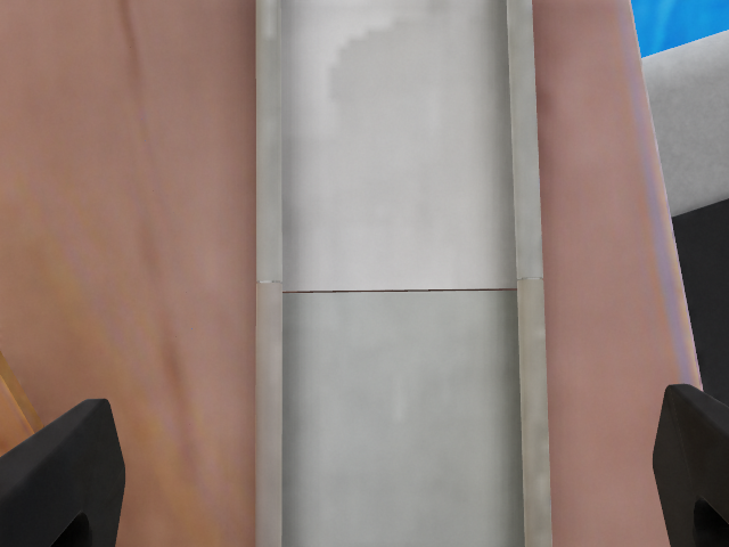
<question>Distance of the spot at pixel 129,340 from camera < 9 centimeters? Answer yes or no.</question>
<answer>no</answer>
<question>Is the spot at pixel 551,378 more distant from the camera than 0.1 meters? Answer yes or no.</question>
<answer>yes</answer>
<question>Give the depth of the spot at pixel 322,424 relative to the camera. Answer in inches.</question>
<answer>6.6 inches</answer>
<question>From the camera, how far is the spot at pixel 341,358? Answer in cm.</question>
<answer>16.9 centimeters</answer>
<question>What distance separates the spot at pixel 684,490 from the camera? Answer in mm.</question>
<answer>106 millimeters</answer>
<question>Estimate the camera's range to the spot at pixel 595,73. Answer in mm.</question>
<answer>188 millimeters</answer>
